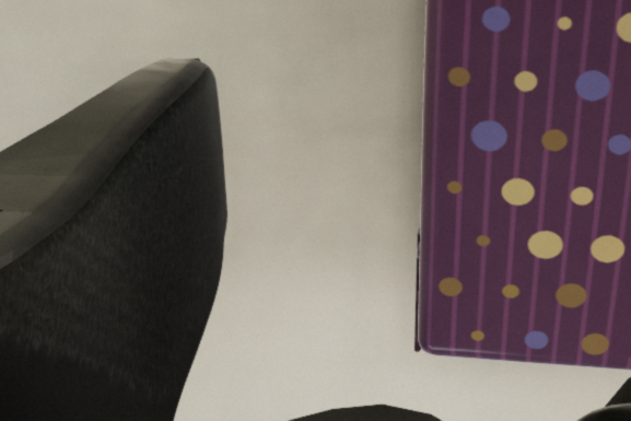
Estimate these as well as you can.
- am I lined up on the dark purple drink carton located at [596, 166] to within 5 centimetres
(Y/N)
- Y
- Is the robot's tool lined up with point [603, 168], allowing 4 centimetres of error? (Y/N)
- Y
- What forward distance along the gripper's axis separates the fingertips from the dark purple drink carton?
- Approx. 3.5 centimetres.
